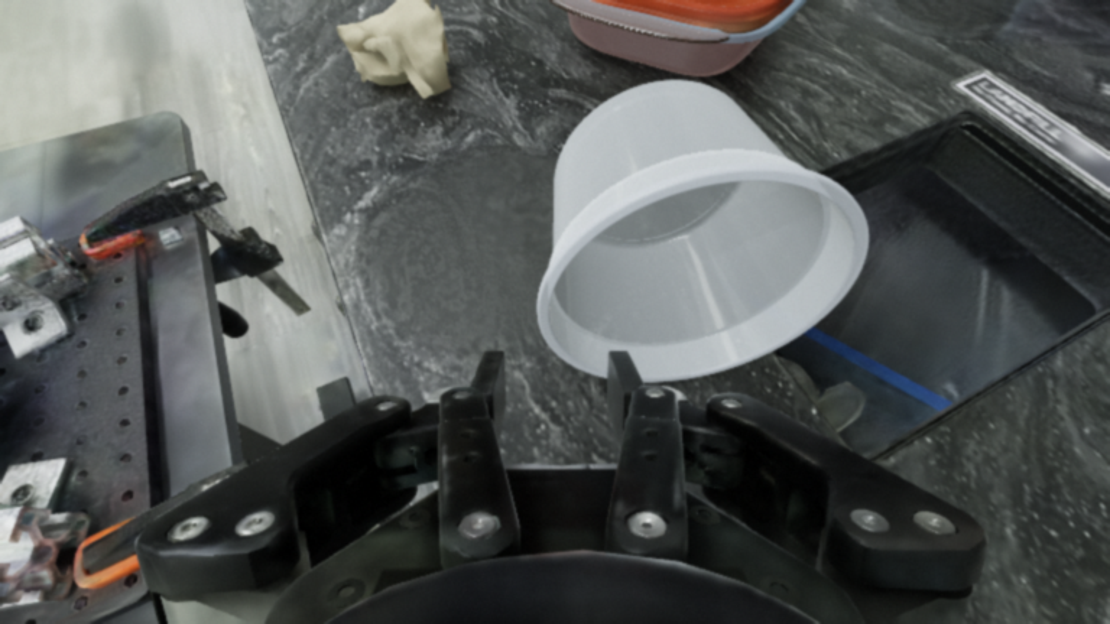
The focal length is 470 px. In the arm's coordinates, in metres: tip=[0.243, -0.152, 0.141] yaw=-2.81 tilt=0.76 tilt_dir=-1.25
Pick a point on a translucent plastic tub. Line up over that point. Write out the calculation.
Translucent plastic tub: pixel (714, 223)
Going straight down, the gripper lands at: (554, 411)
Error right in the picture ≈ 0.081 m
Error up in the picture ≈ 0.094 m
Picture right, in the arm's axes = (cos(yaw), sin(yaw)) = (cos(-2.81), sin(-2.81)) = (-0.946, -0.326)
Picture up, in the arm's axes = (-sin(yaw), cos(yaw)) = (0.326, -0.946)
Move = error right × picture right + error up × picture up = 0.081 × (-0.946, -0.326) + 0.094 × (0.326, -0.946) = (-0.046, -0.115) m
Target = tip + move = (0.243, -0.152) + (-0.046, -0.115) = (0.197, -0.267) m
Distance to move = √((-0.046)² + (-0.115)²) = 0.124 m
Lined up before the move (within 0.02 m)? 0.124 ≥ 0.02, so no
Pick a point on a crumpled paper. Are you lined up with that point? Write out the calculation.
Crumpled paper: pixel (418, 57)
Going straight down, the gripper lands at: (554, 411)
Error right in the picture ≈ -0.087 m
Error up in the picture ≈ 0.223 m
Picture right, in the arm's axes = (cos(yaw), sin(yaw)) = (cos(-2.81), sin(-2.81)) = (-0.946, -0.326)
Picture up, in the arm's axes = (-sin(yaw), cos(yaw)) = (0.326, -0.946)
Move = error right × picture right + error up × picture up = -0.087 × (-0.946, -0.326) + 0.223 × (0.326, -0.946) = (0.155, -0.183) m
Target = tip + move = (0.243, -0.152) + (0.155, -0.183) = (0.398, -0.335) m
Distance to move = √(0.155² + (-0.183)²) = 0.240 m
Lined up (within 0.02 m)? 0.240 ≥ 0.02, so no
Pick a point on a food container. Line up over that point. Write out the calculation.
Food container: pixel (648, 41)
Going straight down, the gripper lands at: (554, 411)
Error right in the picture ≈ 0.061 m
Error up in the picture ≈ 0.244 m
Picture right, in the arm's axes = (cos(yaw), sin(yaw)) = (cos(-2.81), sin(-2.81)) = (-0.946, -0.326)
Picture up, in the arm's axes = (-sin(yaw), cos(yaw)) = (0.326, -0.946)
Move = error right × picture right + error up × picture up = 0.061 × (-0.946, -0.326) + 0.244 × (0.326, -0.946) = (0.022, -0.251) m
Target = tip + move = (0.243, -0.152) + (0.022, -0.251) = (0.265, -0.403) m
Distance to move = √(0.022² + (-0.251)²) = 0.252 m
Lined up before the move (within 0.02 m)? 0.252 ≥ 0.02, so no
